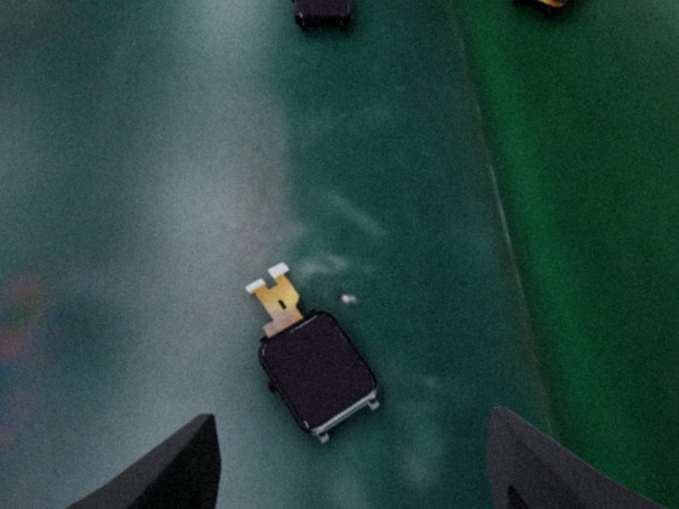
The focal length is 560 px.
[request] How much distance separates the camera from the black housing located at (370,400)?
[reply] 8.9 inches.
[request] Need the farther of the spot at pixel (176,441) and the spot at pixel (632,503) from the camera.
[reply] The spot at pixel (176,441).
[request] Of the spot at pixel (617,496) and the spot at pixel (315,412), which is a longer way from the camera?
[reply] The spot at pixel (315,412).
[request] Estimate depth: the spot at pixel (76,502).
[reply] 2.9 inches.
[request] Give me the range from the camera to the spot at pixel (360,364).
[reply] 9.1 inches.
